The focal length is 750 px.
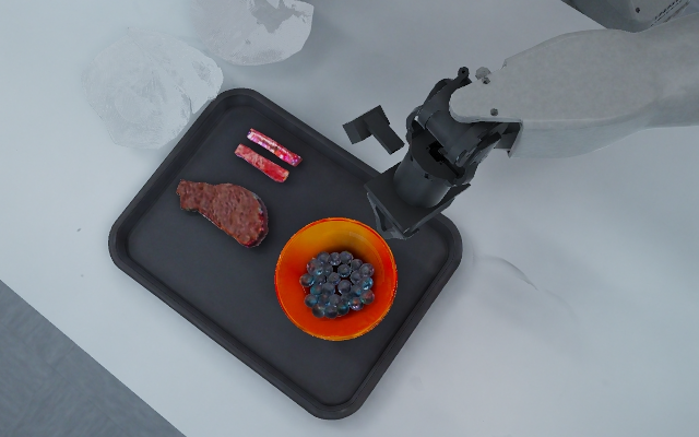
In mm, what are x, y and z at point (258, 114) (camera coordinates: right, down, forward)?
(-131, -150, 1078)

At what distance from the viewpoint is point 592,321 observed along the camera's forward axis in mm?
980

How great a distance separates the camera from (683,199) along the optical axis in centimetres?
100.6

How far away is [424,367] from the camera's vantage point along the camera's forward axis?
38.71 inches

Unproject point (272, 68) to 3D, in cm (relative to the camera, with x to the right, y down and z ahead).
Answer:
(-11.3, -22.0, 109.6)

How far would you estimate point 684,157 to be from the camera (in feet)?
3.343

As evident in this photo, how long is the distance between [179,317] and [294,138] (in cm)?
29.6

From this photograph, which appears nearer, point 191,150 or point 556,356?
point 556,356

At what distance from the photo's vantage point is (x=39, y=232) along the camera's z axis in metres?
1.067

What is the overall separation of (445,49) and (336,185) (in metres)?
0.254

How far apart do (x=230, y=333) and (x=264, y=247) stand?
125 millimetres

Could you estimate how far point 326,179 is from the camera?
1048 mm

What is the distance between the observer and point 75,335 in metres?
1.029

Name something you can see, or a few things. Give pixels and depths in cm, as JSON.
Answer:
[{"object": "red strip", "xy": [262, 165], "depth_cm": 104.3}, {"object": "meat slab", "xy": [222, 204], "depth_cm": 103.3}]

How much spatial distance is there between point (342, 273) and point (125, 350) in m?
0.320

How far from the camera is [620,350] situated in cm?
96.9
